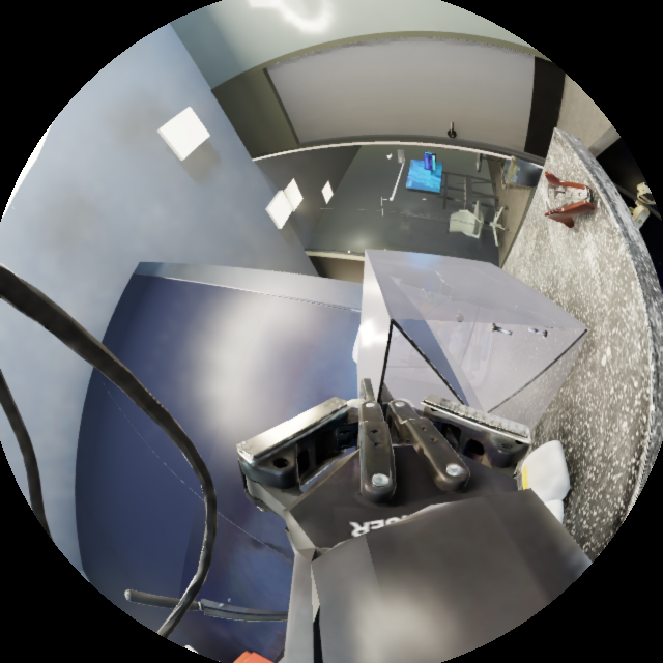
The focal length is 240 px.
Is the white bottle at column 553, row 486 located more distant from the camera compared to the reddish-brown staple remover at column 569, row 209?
Nope.
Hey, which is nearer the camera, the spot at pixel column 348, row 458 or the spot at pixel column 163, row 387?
It looks like the spot at pixel column 348, row 458 is nearer.
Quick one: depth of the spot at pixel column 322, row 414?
Somewhere near 10.2 cm.
